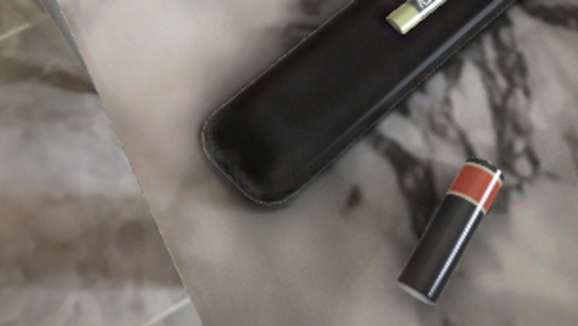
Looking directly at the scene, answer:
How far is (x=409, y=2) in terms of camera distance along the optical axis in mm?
207

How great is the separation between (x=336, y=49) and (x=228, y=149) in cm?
5.2

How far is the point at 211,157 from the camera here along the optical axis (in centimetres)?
19.8

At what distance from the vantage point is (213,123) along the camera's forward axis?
7.77 inches

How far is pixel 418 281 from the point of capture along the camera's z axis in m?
0.180

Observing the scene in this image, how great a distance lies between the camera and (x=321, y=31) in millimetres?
208

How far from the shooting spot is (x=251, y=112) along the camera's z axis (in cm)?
19.8

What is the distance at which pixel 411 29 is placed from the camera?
0.675 ft

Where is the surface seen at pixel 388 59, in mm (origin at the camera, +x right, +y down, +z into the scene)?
(35, -37, 202)

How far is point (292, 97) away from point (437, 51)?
0.055 metres

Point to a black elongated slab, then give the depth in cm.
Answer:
(386, 23), 20.7 cm

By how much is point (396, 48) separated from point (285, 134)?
0.051m

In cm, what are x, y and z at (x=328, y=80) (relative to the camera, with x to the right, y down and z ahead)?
(1.4, -2.9, 20.0)

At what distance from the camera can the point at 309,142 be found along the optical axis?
194 millimetres
